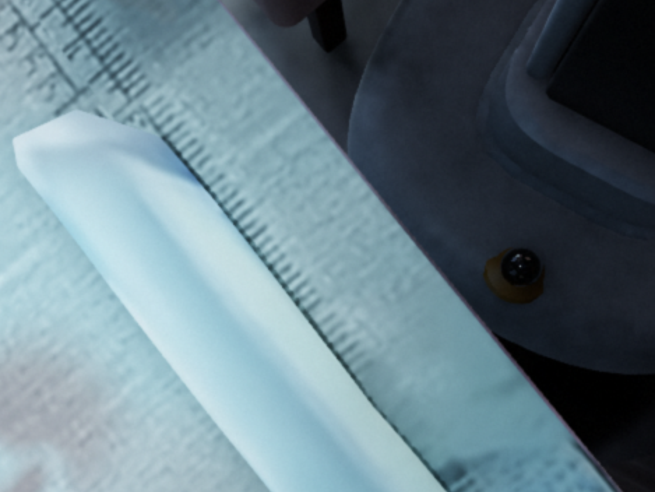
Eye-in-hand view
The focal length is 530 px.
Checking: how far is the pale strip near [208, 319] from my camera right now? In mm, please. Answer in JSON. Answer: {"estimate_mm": 133}
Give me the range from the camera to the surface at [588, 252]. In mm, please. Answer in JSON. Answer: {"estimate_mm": 555}
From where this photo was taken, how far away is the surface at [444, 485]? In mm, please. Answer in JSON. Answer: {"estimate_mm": 126}
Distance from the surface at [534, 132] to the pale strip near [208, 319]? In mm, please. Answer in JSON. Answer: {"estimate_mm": 455}
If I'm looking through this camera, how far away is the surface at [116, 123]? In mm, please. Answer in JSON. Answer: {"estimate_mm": 148}
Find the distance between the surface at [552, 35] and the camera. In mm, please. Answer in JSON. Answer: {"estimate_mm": 429}
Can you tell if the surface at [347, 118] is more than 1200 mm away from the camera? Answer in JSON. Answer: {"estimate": false}
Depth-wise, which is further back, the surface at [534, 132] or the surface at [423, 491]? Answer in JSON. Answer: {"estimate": "surface at [534, 132]"}
